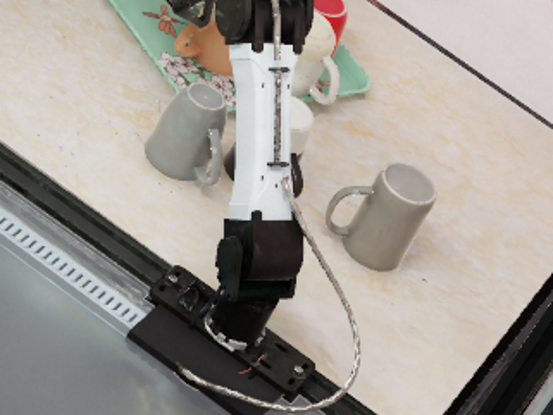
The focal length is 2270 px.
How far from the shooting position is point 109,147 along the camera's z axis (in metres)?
2.734

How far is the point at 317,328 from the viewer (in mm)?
2644

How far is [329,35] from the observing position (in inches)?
114.26

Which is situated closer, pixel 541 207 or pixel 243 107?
pixel 243 107

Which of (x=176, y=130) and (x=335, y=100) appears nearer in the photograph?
(x=176, y=130)

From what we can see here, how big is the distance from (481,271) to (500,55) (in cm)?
46.2

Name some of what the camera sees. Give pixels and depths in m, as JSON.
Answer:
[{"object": "gray mug", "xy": [379, 210], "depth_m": 2.709}]

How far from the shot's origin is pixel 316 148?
289.1 centimetres

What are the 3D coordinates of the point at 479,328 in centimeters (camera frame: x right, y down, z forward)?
(24.8, 14.7, 275.9)

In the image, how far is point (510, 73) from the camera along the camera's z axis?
319.8 cm

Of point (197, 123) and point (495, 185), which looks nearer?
point (197, 123)

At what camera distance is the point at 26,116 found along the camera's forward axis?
271.7cm

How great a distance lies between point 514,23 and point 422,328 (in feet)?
2.034

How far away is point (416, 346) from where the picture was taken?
2.688 meters

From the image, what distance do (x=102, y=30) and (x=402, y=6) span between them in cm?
52.2

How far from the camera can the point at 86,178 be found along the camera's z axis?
267.8cm

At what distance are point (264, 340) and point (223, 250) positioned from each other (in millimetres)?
137

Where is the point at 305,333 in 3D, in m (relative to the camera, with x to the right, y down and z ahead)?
(0.034, 0.146, 2.630)
